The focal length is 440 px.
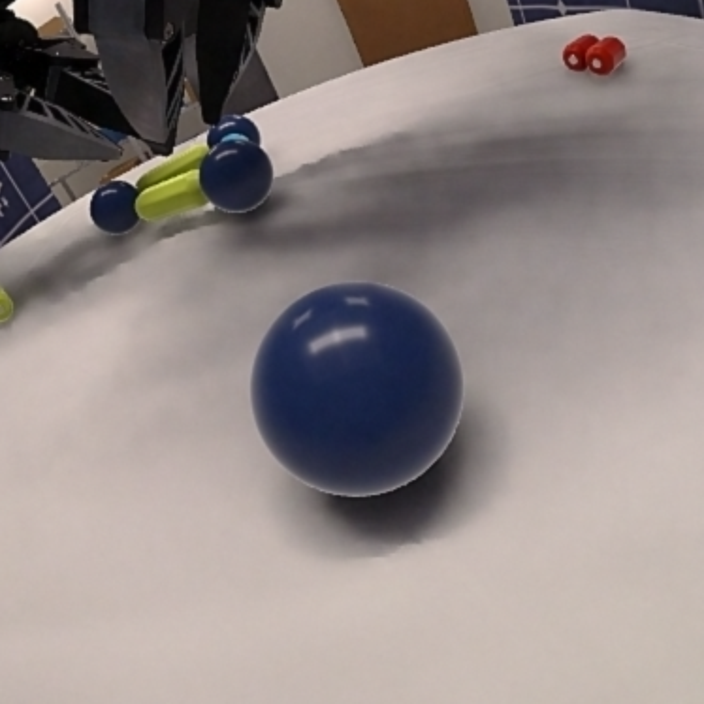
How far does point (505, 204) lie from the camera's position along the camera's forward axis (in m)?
0.132

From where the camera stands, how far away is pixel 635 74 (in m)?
0.193

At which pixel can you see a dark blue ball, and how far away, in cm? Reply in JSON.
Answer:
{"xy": [343, 362], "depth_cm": 5.6}

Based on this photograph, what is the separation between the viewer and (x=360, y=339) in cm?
5.7

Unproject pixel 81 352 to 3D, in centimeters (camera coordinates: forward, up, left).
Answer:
(14.9, -0.2, 10.3)

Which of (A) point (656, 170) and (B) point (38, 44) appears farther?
(B) point (38, 44)

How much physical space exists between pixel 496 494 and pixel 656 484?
0.093 ft

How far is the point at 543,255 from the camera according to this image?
11.0 cm

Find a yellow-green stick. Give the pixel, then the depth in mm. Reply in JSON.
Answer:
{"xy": [155, 209], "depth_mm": 203}

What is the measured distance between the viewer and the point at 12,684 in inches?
2.19

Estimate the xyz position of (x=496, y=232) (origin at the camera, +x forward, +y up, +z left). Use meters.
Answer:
(0.123, 0.034, -0.043)

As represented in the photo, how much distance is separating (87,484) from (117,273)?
13.4cm

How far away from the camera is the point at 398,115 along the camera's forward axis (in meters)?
0.238

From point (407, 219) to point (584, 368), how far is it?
0.272ft

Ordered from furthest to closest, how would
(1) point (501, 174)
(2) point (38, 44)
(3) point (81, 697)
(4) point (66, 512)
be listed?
(2) point (38, 44) → (1) point (501, 174) → (4) point (66, 512) → (3) point (81, 697)

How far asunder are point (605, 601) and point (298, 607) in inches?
1.89

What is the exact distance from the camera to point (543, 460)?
7.2 centimetres

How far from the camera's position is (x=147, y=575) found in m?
0.074

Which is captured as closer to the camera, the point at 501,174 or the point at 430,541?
the point at 430,541
